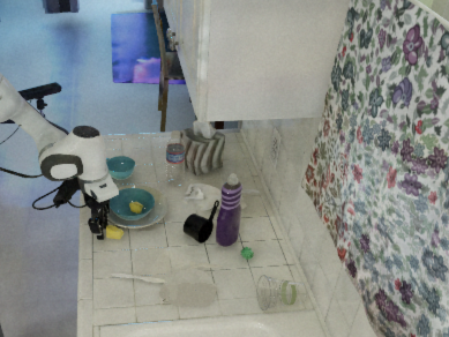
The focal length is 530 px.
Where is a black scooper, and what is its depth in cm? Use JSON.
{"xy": [194, 225], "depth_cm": 156.3}
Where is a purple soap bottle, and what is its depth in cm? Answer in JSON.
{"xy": [230, 211], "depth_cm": 149.9}
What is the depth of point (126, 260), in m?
1.546
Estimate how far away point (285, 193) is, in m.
1.600
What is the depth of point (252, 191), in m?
1.735
